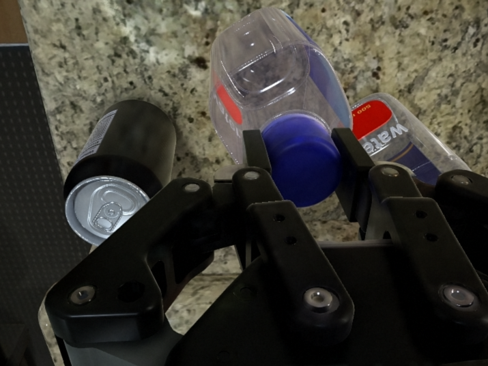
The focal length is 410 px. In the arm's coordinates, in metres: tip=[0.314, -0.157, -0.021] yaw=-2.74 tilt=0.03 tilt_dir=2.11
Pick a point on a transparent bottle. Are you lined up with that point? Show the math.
Transparent bottle: pixel (256, 90)
Going straight down, the gripper lands at: (280, 117)
Offset right in the image ~ -0.012 m
Offset up in the image ~ 0.019 m
Image right, in the arm's axes = (cos(yaw), sin(yaw)) = (cos(-2.74), sin(-2.74)) = (-0.920, -0.391)
Image up, in the arm's axes = (-sin(yaw), cos(yaw)) = (0.391, -0.920)
Move = offset right * image right + offset up * image up = -0.012 * (-0.920, -0.391) + 0.019 * (0.391, -0.920) = (0.018, -0.013) m
Target = tip + move = (0.314, -0.157) + (0.018, -0.013) = (0.332, -0.170) m
Distance to move = sqrt(0.018**2 + (-0.013)**2) = 0.022 m
Lined up (within 0.02 m)? 0.022 >= 0.02, so no
